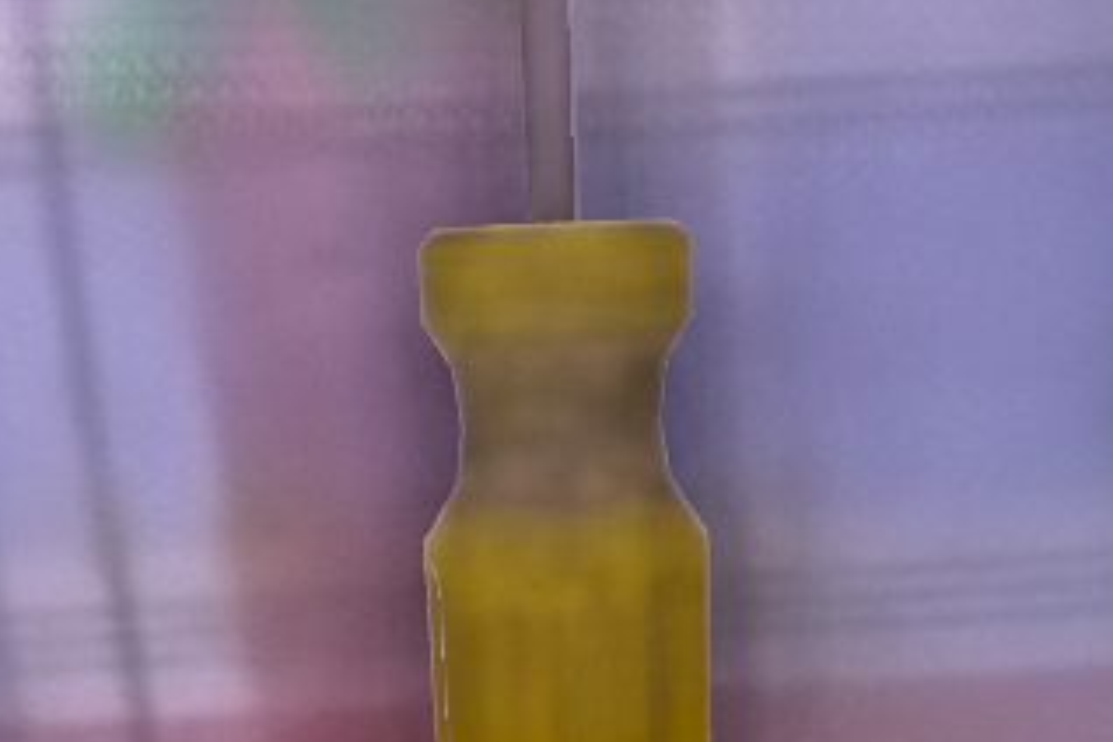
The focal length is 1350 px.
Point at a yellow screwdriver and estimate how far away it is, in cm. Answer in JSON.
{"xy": [547, 435], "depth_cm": 8.5}
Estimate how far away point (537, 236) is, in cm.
8.0
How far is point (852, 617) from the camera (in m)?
0.115
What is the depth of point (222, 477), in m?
0.112
